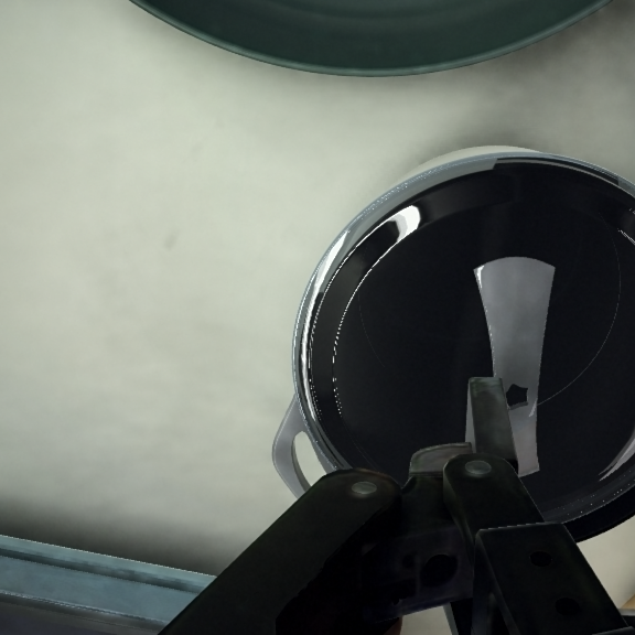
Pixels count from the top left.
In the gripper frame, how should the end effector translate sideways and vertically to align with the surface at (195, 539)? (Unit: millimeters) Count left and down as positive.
[+128, +117]
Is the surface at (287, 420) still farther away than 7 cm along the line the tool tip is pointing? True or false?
false
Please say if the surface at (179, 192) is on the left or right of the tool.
left
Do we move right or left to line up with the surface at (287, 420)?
left
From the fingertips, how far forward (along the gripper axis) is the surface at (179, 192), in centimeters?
11.9
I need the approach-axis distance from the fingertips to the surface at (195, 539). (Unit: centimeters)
11.7
